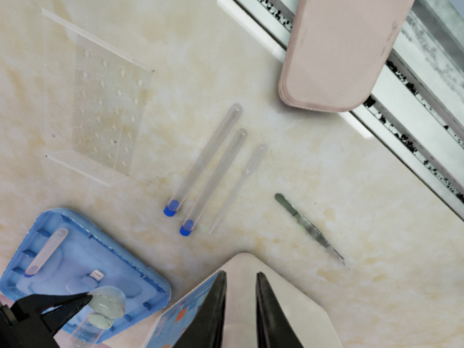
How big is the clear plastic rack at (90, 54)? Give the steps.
True size ≈ 13.2 cm
Edge pixels: (68, 167), (98, 37)
Apparent size = √((98 - 68)² + (167 - 37)²) = 133 px
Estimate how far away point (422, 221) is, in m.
0.193
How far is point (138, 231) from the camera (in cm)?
25.4
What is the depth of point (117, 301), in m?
0.240
